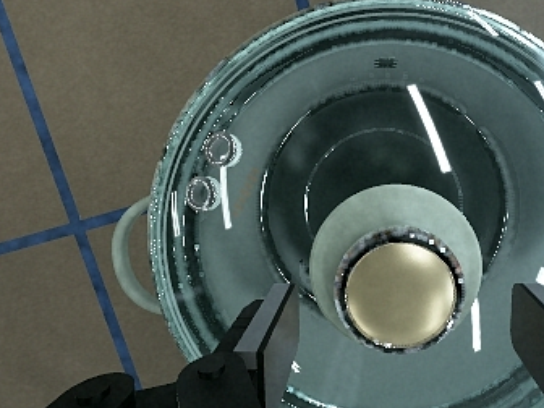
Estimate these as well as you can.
Input: Going by depth from the camera, is the point at (153,15) the nearer one relative to the point at (73,212)?
Output: yes
Input: distance from camera to the point at (8,386)?
Output: 43.6 centimetres
Input: Let me know the depth of the point at (337,287).
Output: 12.9 centimetres
Input: From the camera, how far is the point at (133,148)?
Output: 35.2 centimetres
Input: Could you estimate how far the point at (135,0) is from the camera?
Output: 32.4 centimetres
Input: From the point at (153,15), how far is the point at (337,287)?
Output: 29.4 centimetres
Input: What distance separates the point at (59,136) from the camera?
Output: 36.8 centimetres
